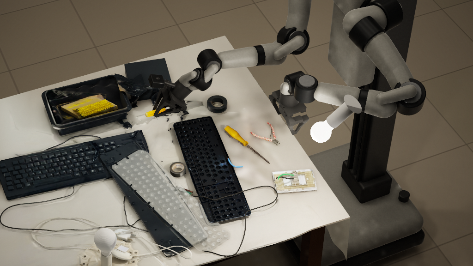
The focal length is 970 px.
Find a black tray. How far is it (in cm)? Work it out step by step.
Position in the image: (108, 93)
Endpoints: (48, 114), (126, 94)
Apparent size = √((126 − 48)² + (114 − 94)²) = 81 px
Real size ≈ 25.6 cm
Depth = focal length × real size ÷ apparent size = 970 × 25.6 ÷ 81 = 306.6 cm
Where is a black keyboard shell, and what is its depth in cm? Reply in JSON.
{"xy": [204, 163], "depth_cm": 296.4}
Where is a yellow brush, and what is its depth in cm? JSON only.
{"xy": [99, 105], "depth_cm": 307.7}
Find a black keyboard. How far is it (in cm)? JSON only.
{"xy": [26, 179], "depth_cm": 290.4}
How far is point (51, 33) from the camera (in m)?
4.554
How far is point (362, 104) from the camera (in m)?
2.638
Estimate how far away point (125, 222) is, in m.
2.809
